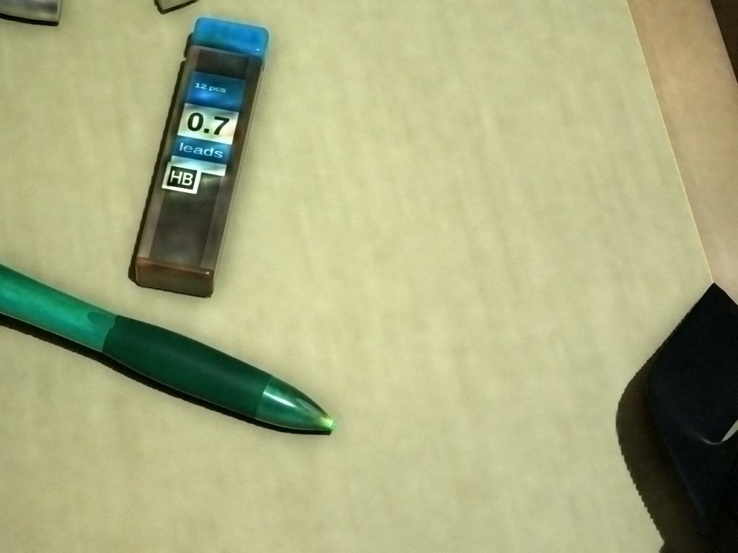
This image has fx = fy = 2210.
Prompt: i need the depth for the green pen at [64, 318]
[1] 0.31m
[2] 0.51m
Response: 2

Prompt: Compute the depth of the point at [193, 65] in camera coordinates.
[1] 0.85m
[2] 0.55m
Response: 2

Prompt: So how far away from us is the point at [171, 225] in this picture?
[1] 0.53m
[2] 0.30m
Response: 1

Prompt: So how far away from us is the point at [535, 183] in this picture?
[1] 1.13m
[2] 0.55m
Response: 2

